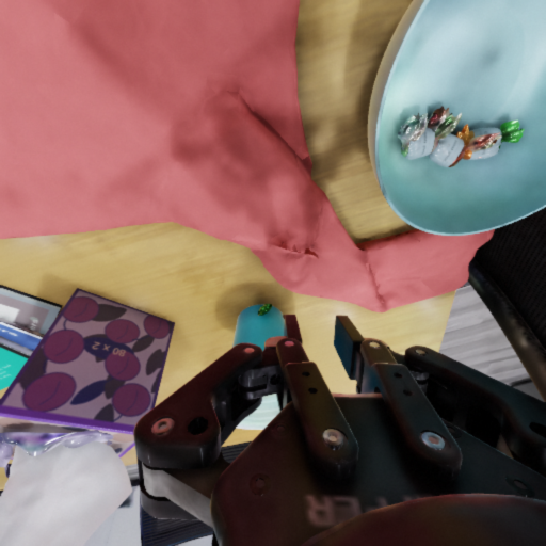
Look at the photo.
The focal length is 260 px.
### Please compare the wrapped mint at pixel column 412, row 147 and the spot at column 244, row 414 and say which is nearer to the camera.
spot at column 244, row 414

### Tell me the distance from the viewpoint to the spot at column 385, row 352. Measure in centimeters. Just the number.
11.5

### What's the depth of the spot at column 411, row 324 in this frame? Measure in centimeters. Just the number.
38.4

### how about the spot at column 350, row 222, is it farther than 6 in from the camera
Yes

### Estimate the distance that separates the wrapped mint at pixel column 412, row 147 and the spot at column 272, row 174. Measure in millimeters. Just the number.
111

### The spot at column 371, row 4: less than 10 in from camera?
Yes

